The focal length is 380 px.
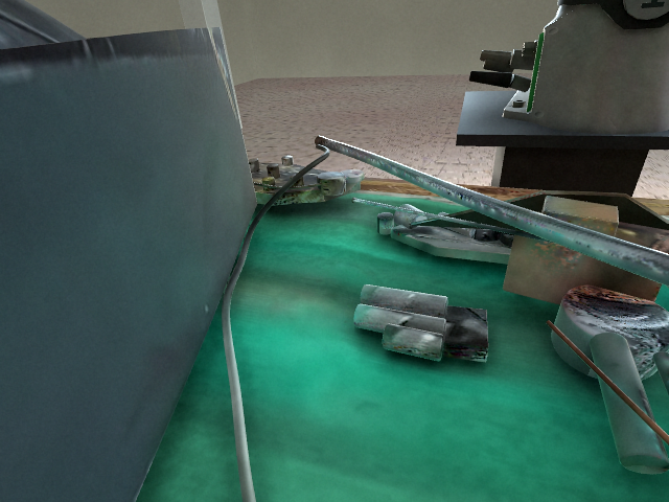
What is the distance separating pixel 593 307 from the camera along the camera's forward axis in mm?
153

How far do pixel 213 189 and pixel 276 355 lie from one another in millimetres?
85

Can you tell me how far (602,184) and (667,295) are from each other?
274 millimetres

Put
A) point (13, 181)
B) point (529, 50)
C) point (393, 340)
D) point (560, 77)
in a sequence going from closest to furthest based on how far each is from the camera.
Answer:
point (13, 181), point (393, 340), point (560, 77), point (529, 50)

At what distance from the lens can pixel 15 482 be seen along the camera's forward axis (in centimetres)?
7.1

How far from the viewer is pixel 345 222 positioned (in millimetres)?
277

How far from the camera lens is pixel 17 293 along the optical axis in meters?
0.07

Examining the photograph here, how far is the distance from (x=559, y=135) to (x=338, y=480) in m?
0.37

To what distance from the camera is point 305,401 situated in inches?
6.10

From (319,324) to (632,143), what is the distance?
0.35 metres

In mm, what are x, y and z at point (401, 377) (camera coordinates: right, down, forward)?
(29, 54, 162)

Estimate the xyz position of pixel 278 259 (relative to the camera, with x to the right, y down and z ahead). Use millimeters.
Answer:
(-37, 6, 248)

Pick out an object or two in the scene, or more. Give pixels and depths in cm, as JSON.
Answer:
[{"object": "long thin grey strip", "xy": [636, 255], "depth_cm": 12.6}]

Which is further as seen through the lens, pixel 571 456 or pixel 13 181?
pixel 571 456

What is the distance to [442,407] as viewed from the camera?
148mm

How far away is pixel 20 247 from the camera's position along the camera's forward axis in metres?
0.08

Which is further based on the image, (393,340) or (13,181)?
(393,340)

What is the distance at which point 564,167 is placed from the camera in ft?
1.38
